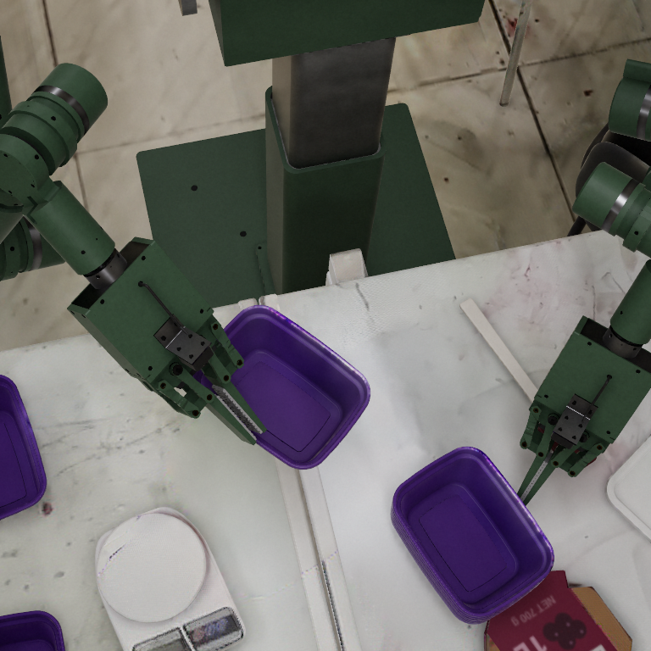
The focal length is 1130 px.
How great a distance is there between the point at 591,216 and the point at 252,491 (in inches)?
20.72

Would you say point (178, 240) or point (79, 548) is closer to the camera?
point (79, 548)

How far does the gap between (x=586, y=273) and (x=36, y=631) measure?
2.626 ft

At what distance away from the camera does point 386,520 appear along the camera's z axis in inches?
52.51

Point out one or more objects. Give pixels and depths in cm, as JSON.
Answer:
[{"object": "purple tub", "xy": [466, 538], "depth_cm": 127.9}, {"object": "white kitchen scale", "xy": [152, 561], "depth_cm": 126.9}]

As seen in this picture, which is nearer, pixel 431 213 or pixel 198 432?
pixel 198 432

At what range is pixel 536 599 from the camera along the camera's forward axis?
129.2 cm

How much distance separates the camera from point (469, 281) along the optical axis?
145.5cm

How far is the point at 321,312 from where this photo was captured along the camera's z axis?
143.0 cm

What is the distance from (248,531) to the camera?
4.337 ft

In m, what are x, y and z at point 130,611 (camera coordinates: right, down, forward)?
(-0.215, 0.315, 1.248)

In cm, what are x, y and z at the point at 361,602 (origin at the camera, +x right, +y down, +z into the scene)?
(4.1, 31.7, 129.7)

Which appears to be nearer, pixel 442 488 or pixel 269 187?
pixel 442 488

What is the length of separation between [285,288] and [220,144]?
41.5cm

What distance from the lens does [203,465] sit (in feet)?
4.428

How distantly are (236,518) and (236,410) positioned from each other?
258mm

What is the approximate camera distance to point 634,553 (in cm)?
133.1

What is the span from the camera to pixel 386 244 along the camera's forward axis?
2114 mm
